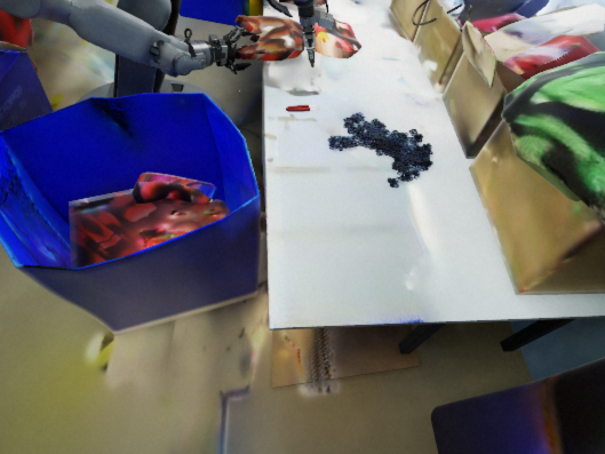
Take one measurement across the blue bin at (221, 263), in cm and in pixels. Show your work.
Actual size ≈ 67.7 cm
Opposite edges: (91, 97), (155, 325)
Size in pixels = sqrt((155 - 91)^2 + (325 - 97)^2) = 237 px
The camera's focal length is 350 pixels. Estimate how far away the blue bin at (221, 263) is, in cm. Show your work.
Distance from the camera = focal length * actual size / size in pixels = 350 * 67.7 / 237 = 100.0 cm
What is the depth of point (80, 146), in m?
0.942
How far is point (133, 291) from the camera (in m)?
0.846
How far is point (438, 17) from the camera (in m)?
1.150
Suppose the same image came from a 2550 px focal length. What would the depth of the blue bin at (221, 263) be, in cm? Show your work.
Distance from the camera = focal length * actual size / size in pixels = 2550 * 67.7 / 237 = 728.4 cm
